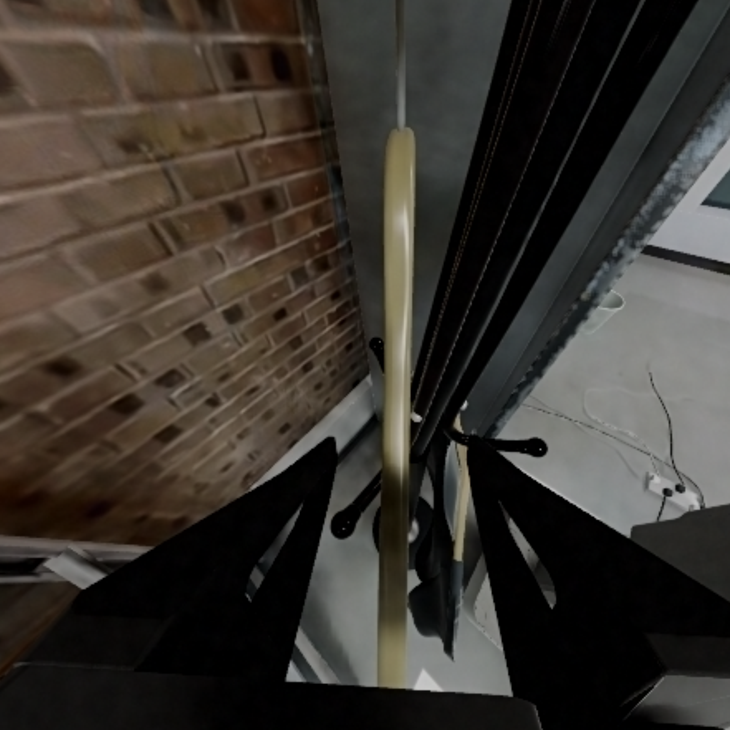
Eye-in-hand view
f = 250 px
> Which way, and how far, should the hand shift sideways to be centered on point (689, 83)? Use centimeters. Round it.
27 right
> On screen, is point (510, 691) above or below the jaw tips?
below
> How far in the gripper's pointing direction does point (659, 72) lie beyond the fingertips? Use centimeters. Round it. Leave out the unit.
27
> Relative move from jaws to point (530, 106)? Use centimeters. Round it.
4 right, 12 up and 3 forward
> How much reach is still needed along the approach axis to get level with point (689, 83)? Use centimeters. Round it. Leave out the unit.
26
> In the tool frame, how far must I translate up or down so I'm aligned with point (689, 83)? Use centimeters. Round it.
22 up
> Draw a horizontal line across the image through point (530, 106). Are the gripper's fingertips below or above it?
below
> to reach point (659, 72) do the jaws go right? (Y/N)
Y
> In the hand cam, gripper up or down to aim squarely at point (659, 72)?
up
